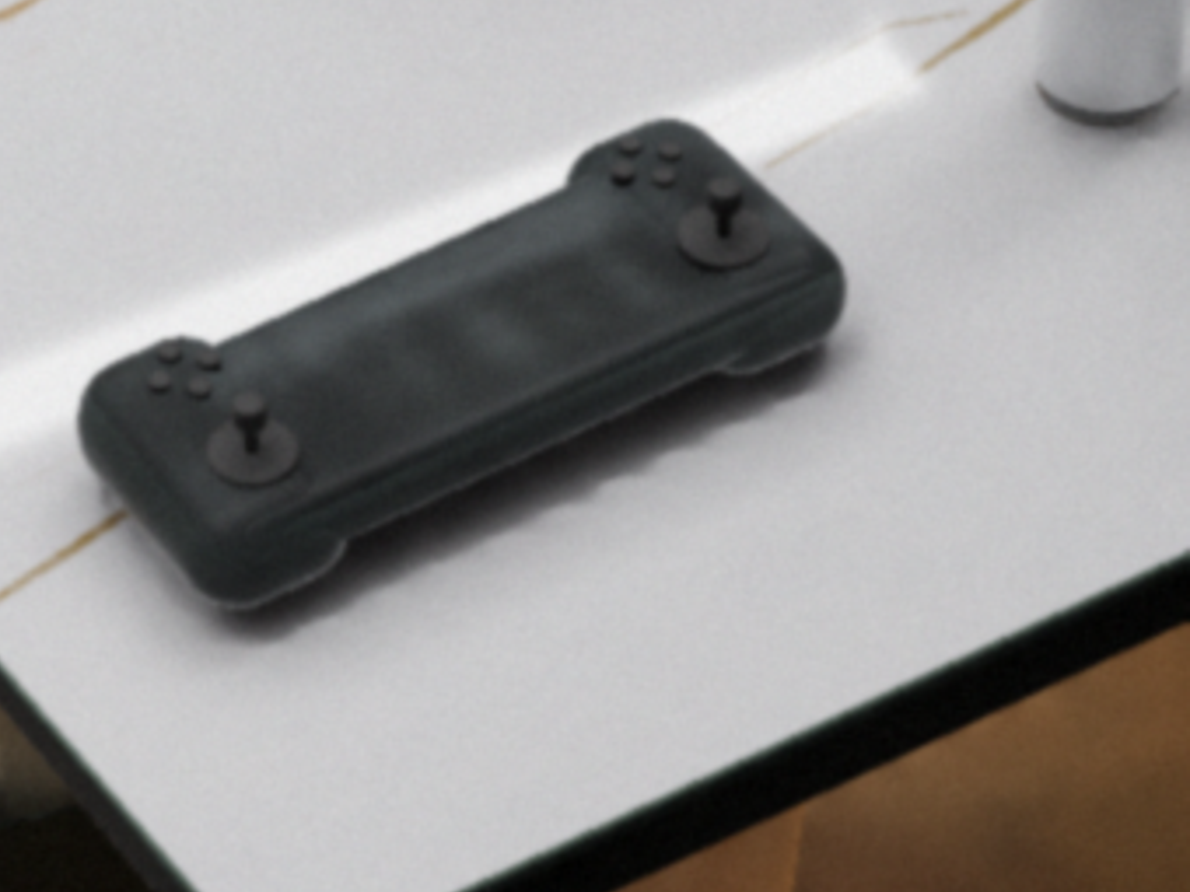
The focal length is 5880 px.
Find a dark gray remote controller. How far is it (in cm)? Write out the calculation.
Location: (264, 477)
Edge pixels: (126, 510), (783, 204)
Apparent span = sqrt((783 - 126)^2 + (510 - 204)^2) = 725 px
Physical span ≈ 20.9 cm
Depth = focal length * physical span / apparent span = 5880 * 20.9 / 725 = 169.5 cm
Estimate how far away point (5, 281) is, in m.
1.71
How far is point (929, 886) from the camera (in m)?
2.53
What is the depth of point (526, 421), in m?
1.60
